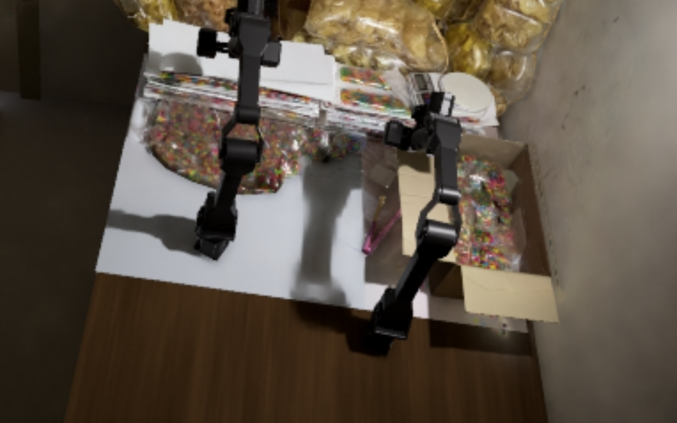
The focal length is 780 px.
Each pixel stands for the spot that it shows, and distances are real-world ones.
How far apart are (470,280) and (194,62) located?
0.877 metres

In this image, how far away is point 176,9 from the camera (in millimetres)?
2245

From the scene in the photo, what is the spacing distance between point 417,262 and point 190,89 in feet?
2.583

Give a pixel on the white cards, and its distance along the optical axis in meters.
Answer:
(300,87), 2.047 meters

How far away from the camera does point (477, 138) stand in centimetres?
213.1

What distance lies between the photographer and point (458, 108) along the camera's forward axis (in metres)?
2.125

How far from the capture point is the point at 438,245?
1.593m

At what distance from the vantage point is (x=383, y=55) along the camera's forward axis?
2.192 meters

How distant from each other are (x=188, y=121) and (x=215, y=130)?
2.82 inches

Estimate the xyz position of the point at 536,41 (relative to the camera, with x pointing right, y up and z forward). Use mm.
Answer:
(562, 484, 2194)

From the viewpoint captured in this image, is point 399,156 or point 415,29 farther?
point 415,29

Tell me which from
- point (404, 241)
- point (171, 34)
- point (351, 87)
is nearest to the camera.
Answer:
point (404, 241)

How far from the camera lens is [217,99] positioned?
81.34 inches

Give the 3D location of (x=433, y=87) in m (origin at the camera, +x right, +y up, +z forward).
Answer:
(0.264, 0.346, 2.158)

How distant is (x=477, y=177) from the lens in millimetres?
2139

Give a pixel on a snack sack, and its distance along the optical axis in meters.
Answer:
(350,52), 2.171 meters

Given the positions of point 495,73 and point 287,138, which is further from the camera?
point 495,73

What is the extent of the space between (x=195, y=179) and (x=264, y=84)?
1.009 ft

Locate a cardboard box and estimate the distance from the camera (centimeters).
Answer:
(527, 285), 187.6 centimeters

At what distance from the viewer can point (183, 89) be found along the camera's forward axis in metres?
2.032
